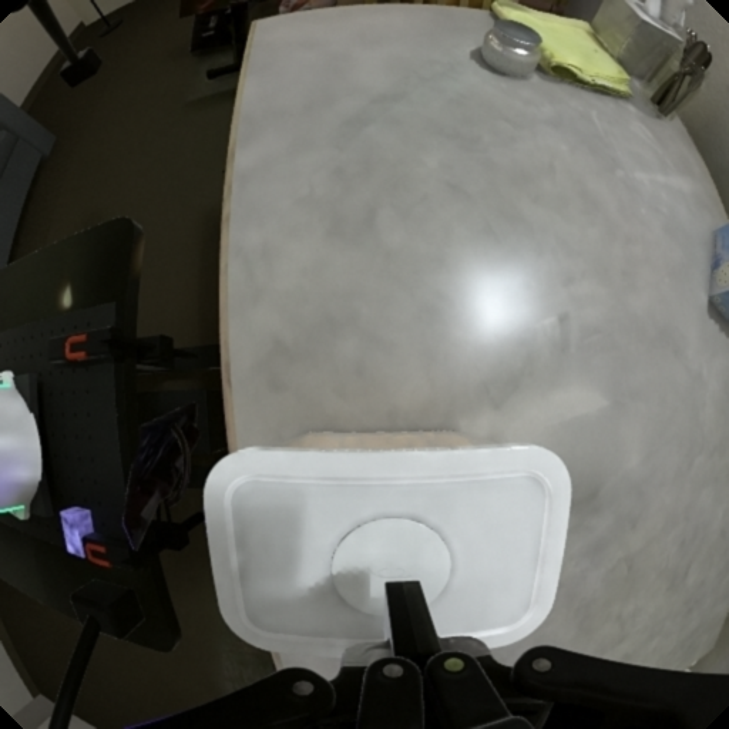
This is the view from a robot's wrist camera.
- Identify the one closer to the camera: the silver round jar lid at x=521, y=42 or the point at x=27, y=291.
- the silver round jar lid at x=521, y=42
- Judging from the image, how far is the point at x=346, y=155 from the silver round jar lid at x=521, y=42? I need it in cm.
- around 28.6 centimeters
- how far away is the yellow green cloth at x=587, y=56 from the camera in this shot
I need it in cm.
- around 29.8 centimeters
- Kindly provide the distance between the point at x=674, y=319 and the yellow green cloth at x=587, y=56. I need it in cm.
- around 42.8 centimeters
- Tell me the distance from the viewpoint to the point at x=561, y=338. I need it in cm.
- around 29.1 centimeters
